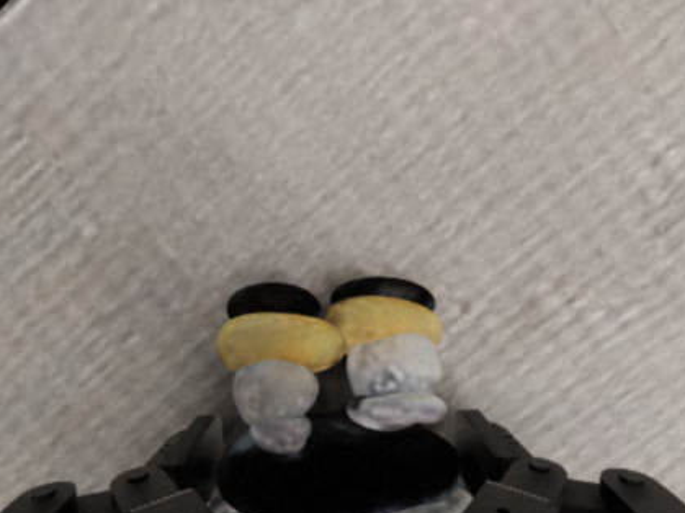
the spot at pixel (43, 224) z-depth ... 0.154 meters.
the spot at pixel (36, 165) distance from viewpoint ... 0.152 meters.
TCP centering move for the spot at pixel (36, 165) ... 0.110 meters left and 0.096 meters up.
forward distance from the fingertips along the gripper's pointing direction to the spot at pixel (625, 31) ... 0.018 meters.
the spot at pixel (625, 31) left or right of hand ... Right.
